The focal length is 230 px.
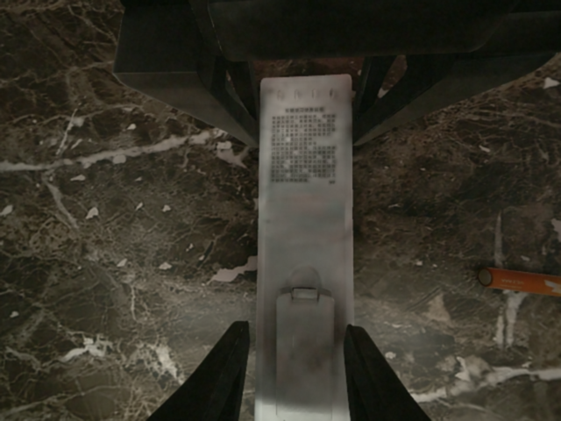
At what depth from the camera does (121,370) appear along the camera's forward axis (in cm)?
13.1

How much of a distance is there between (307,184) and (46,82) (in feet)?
0.566

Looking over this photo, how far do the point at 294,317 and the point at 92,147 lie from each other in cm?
15.1

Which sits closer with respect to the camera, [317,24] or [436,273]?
[317,24]

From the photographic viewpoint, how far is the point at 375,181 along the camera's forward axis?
0.417 ft

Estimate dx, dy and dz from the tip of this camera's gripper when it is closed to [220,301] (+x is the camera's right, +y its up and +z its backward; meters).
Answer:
(-0.040, 0.000, -0.036)

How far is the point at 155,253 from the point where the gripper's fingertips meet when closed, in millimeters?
91

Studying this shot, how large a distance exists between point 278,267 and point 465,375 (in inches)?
4.68

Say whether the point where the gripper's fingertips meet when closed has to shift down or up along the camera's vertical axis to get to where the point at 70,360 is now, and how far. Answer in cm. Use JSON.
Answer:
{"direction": "down", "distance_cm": 3.5}

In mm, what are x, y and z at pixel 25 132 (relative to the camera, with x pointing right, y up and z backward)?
(-156, 48, -138)

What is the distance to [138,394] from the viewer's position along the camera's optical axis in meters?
0.130

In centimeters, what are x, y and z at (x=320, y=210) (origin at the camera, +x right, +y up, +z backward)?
(1.9, 0.0, -11.0)

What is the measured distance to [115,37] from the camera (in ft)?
0.451

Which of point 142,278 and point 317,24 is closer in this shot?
point 317,24

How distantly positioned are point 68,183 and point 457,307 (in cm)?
23.4

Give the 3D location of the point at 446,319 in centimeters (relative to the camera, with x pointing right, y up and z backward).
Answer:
(9.0, -5.9, -12.3)

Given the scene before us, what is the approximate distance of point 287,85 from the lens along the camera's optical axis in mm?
114

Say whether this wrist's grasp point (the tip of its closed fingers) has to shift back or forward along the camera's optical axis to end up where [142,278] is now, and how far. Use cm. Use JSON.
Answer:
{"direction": "forward", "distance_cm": 3.8}

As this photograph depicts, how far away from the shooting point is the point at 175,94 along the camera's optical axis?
2.28 inches

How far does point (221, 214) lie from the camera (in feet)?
0.429

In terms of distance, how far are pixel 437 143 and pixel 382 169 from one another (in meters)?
0.034

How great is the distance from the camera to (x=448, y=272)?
4.87 inches

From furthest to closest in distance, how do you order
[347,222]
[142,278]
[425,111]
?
[142,278], [347,222], [425,111]

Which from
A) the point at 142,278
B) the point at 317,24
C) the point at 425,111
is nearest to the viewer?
the point at 317,24

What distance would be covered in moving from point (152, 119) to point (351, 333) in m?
0.151

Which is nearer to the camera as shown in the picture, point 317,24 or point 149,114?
point 317,24

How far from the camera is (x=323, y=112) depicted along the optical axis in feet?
0.364
